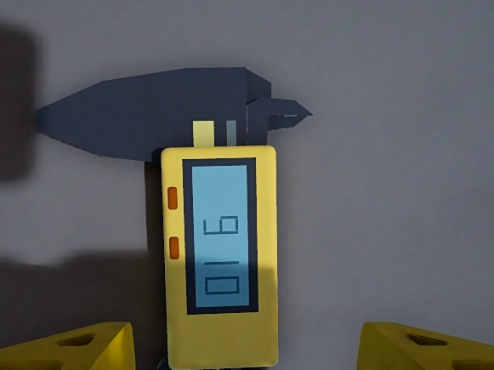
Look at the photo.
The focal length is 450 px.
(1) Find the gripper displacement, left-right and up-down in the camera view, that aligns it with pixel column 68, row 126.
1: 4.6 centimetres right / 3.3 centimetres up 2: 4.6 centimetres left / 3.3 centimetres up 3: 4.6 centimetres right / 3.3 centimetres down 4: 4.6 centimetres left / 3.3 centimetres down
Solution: 2
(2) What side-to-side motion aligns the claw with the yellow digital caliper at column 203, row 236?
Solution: 1.0 centimetres left.
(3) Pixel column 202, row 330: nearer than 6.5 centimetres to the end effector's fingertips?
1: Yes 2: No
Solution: 1
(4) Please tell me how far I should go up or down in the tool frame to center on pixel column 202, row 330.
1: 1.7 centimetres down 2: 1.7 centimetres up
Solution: 1
